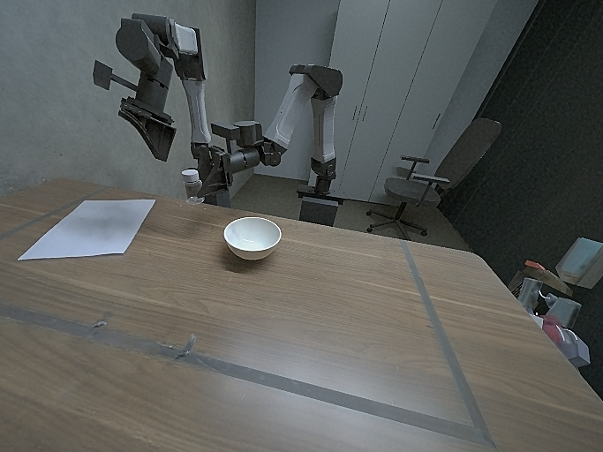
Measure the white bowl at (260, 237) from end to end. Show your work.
Physical size ≈ 13.8 cm
Endpoints: (224, 238), (280, 238)
Size in the image = 280 - 224 = 56 px
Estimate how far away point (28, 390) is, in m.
0.293
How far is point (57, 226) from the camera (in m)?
0.578
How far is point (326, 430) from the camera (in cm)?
28.3
